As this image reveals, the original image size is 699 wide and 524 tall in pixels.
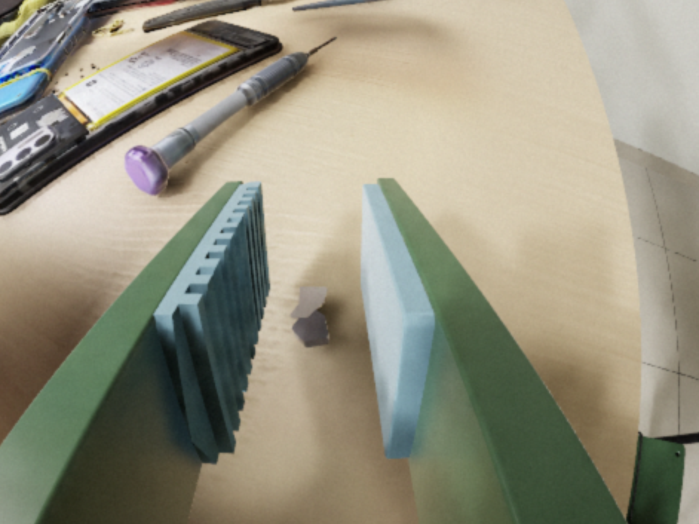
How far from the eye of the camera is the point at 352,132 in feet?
0.481

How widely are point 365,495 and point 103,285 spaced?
0.301 feet

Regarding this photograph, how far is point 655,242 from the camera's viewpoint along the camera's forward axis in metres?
1.127

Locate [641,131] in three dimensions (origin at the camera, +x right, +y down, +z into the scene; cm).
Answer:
(119.3, -50.4, 127.4)

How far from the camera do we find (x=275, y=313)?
101 millimetres

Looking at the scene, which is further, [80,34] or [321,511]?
[80,34]

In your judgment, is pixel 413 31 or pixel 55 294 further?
pixel 413 31

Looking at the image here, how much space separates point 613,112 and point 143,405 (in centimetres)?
174.3

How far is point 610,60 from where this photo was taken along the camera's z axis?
3.711 feet

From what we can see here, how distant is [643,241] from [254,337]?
58.22 inches

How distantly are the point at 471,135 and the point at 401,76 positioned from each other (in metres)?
0.052

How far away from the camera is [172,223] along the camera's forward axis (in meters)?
0.118

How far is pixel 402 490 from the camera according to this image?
7.6 cm

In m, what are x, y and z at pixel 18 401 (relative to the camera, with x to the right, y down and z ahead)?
(-0.090, 0.040, 0.080)

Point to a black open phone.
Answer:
[122,86]

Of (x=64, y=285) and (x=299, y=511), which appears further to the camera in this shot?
(x=64, y=285)

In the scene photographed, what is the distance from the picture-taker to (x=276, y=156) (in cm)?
13.8

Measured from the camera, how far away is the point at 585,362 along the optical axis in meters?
0.093
